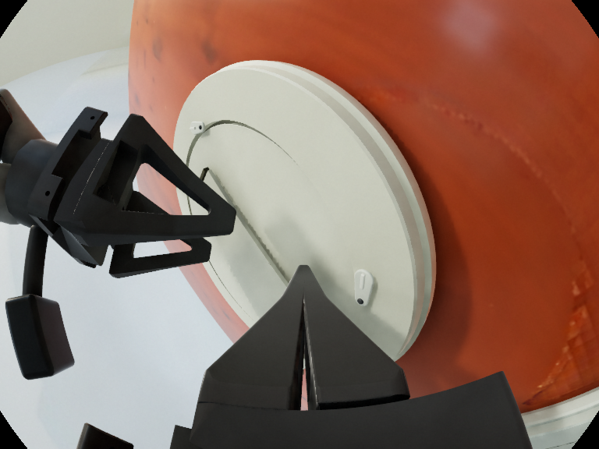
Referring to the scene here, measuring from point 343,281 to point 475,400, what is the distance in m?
0.08

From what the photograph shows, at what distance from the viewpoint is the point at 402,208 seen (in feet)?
0.25

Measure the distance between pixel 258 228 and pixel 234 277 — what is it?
3.21 inches

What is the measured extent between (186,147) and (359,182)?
14.4 centimetres

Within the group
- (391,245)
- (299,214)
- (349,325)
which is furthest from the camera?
(299,214)

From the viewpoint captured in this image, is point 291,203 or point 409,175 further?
point 291,203

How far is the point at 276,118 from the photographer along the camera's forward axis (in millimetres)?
94

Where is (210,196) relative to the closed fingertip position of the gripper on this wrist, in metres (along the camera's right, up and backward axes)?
(-0.048, 0.039, -0.004)

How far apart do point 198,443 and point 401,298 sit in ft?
0.27

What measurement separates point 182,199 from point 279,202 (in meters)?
0.14

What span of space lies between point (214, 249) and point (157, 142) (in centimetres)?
12.3

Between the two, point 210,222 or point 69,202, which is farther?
point 210,222

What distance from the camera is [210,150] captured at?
0.14m

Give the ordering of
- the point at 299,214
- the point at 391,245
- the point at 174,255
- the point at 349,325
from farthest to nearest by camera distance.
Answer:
the point at 174,255, the point at 299,214, the point at 391,245, the point at 349,325

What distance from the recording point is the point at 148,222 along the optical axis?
9.2cm

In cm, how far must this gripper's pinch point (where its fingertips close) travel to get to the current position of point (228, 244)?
7.3

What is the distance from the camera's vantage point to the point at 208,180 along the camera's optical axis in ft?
0.50

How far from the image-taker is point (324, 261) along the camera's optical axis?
0.11m

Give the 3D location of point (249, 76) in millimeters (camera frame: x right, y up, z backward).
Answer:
(-23, 66, -93)

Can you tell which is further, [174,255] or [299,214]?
[174,255]

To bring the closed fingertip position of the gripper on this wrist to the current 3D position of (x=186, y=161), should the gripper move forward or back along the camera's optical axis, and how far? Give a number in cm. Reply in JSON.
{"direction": "forward", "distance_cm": 5.9}

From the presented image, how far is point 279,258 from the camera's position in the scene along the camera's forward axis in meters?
0.14

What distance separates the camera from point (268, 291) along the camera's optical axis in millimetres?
152

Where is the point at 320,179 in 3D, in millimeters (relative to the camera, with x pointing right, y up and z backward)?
(8, 17, -92)

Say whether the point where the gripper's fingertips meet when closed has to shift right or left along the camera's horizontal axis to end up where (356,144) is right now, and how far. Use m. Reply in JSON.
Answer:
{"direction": "right", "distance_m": 0.017}

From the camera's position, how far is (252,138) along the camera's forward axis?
11.1cm

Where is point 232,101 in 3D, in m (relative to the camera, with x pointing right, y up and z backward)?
(-0.033, 0.061, -0.108)
